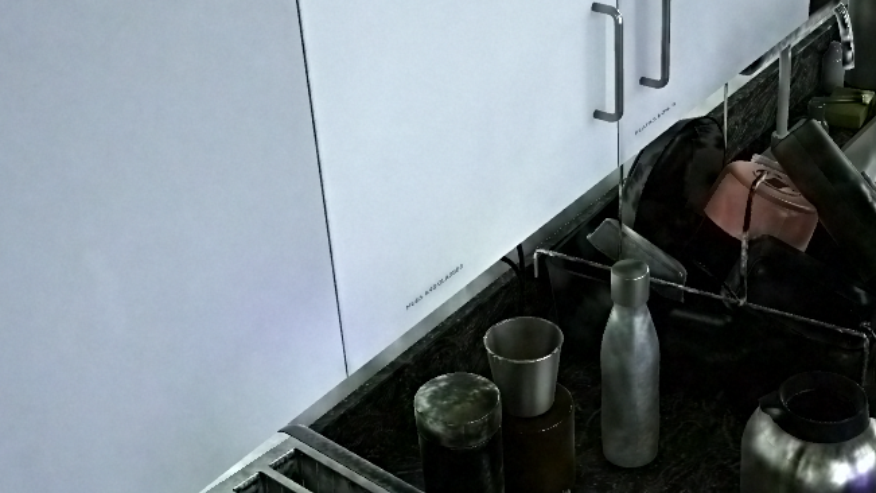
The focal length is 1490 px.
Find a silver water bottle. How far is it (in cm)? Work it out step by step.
Position in the image: (635, 439)
Opposite edges: (601, 385), (659, 385)
Size in pixels = 659 - 601 = 58 px
Physical size ≈ 6.6 cm
Depth = focal length × physical size / size in pixels = 1490 × 6.6 / 58 = 169.6 cm
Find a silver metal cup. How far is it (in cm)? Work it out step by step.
Position in the image: (530, 375)
Opposite edges: (523, 316), (523, 417)
Size in pixels = 417 - 316 = 101 px
Physical size ≈ 11.3 cm
Depth = focal length × physical size / size in pixels = 1490 × 11.3 / 101 = 166.7 cm
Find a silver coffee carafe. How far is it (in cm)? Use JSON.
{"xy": [794, 449], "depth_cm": 157.8}
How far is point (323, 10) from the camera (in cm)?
100.1
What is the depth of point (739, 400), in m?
1.835
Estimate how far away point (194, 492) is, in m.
1.042
